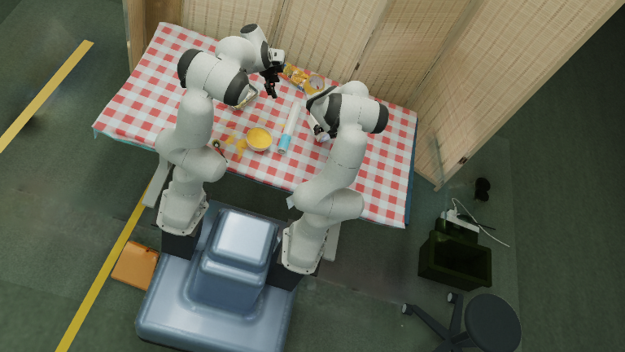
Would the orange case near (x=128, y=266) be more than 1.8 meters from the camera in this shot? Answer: yes
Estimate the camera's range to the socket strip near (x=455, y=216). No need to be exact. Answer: 3.1 meters
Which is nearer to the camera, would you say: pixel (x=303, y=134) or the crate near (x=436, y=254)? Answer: pixel (x=303, y=134)
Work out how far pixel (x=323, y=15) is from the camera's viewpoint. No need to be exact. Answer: 2.3 meters
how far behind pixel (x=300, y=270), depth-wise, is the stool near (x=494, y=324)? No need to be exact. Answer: 0.4 meters
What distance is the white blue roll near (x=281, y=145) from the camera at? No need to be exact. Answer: 2.1 meters
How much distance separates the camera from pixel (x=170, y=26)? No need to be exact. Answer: 2.3 meters
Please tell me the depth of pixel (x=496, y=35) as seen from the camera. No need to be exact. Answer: 2.3 meters
